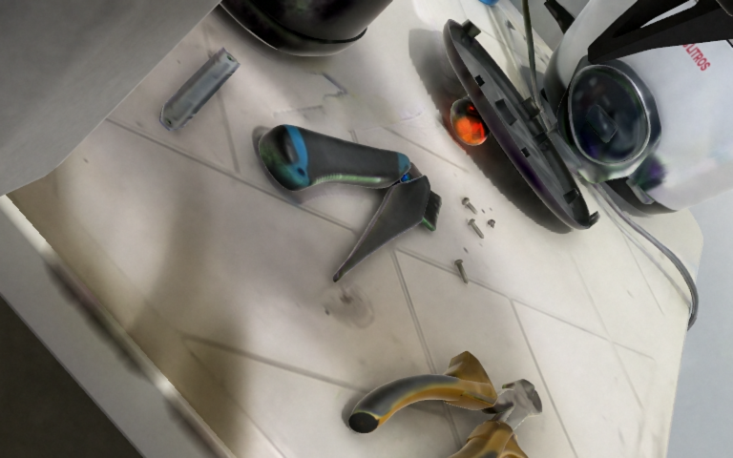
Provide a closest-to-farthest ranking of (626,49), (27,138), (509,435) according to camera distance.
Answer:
(27,138), (626,49), (509,435)

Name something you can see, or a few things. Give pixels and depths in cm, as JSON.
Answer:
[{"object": "power cord", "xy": [691, 284], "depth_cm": 98.5}, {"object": "grey metal strip", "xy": [209, 84], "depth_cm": 62.1}, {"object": "black base cover", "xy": [522, 129], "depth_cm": 94.0}]

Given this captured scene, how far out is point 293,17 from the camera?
2.246ft

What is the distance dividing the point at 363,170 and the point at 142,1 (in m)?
0.430

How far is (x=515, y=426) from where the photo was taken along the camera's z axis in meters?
0.597

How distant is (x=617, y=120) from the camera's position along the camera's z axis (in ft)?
3.096

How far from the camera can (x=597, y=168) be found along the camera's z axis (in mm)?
975

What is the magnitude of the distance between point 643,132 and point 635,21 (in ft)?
1.373

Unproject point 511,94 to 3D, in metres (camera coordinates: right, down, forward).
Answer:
(0.126, -0.117, 0.976)

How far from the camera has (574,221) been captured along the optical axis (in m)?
0.844

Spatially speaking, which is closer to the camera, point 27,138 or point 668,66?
point 27,138

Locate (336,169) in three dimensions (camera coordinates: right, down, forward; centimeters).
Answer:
(-1.7, -3.4, 64.5)

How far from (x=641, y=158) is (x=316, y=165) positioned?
0.415 m

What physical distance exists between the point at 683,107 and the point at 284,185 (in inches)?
17.30

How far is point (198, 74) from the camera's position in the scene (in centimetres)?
61.4

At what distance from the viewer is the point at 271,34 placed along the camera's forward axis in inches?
26.97

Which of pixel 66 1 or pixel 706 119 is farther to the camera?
pixel 706 119

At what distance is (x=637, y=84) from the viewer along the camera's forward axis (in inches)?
36.50
